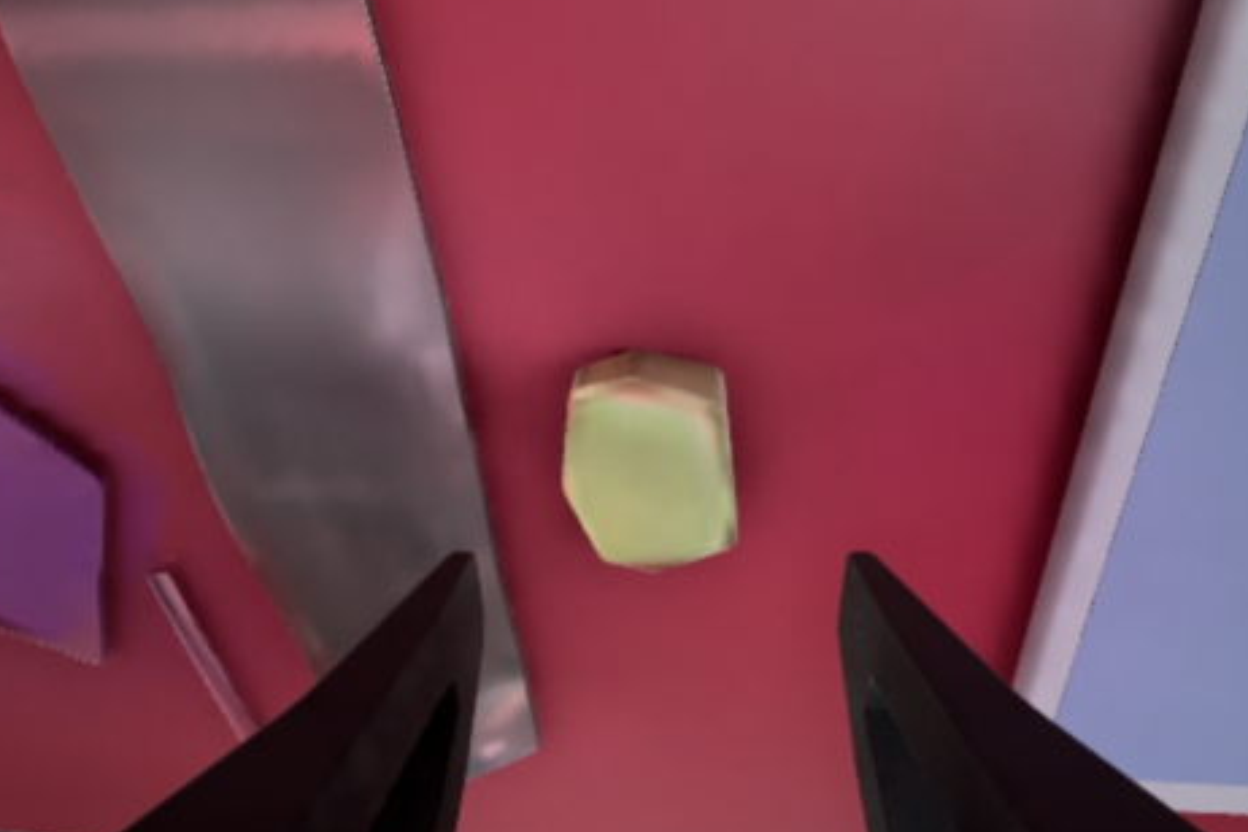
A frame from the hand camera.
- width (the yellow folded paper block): 2.7 centimetres
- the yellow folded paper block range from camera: 13.0 centimetres
